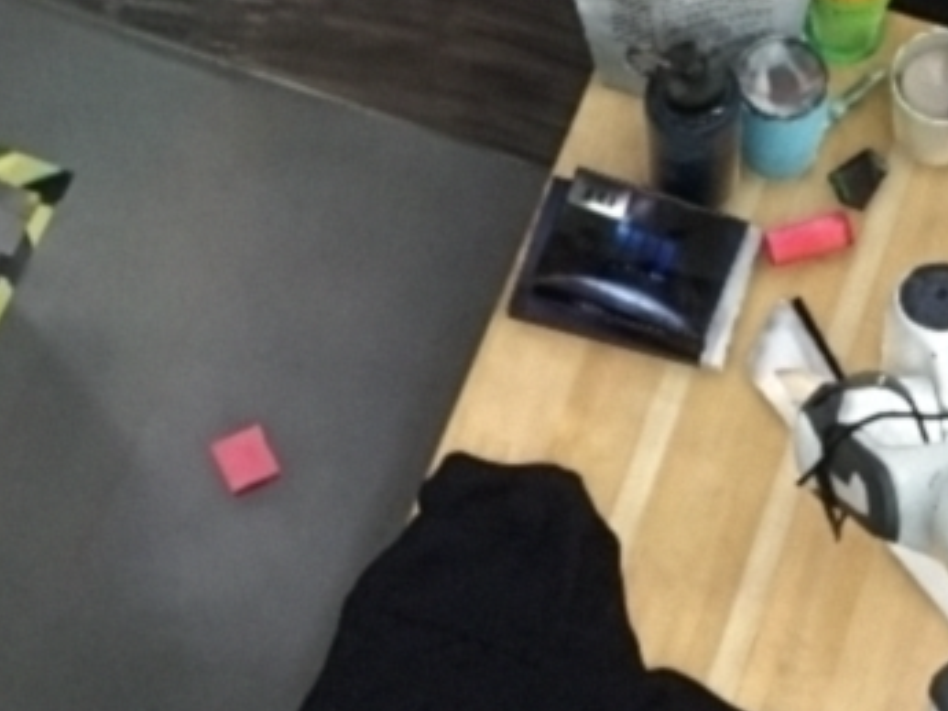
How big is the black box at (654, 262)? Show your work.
Physical span ≈ 17.9 cm
Edge pixels: (552, 228), (730, 287)
Span in the image = √((730 − 552)² + (287 − 228)²) = 188 px
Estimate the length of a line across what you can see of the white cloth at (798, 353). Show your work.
Physical span ≈ 7.8 cm
Edge pixels: (758, 386), (821, 335)
Span in the image = √((821 − 758)² + (386 − 335)²) = 81 px
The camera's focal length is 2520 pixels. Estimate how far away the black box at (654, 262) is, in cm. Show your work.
Distance from the camera = focal length × physical span ÷ span in the image = 2520 × 17.9 ÷ 188 = 239.9 cm
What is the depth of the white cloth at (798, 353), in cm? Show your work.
Distance from the camera = focal length × physical span ÷ span in the image = 2520 × 7.8 ÷ 81 = 242.7 cm
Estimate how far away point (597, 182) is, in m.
2.415
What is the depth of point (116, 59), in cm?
371.8
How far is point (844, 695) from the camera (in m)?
2.244
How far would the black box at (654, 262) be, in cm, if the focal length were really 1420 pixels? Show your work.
Distance from the camera = focal length × physical span ÷ span in the image = 1420 × 17.9 ÷ 188 = 135.2 cm
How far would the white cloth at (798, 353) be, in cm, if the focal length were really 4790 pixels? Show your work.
Distance from the camera = focal length × physical span ÷ span in the image = 4790 × 7.8 ÷ 81 = 461.3 cm
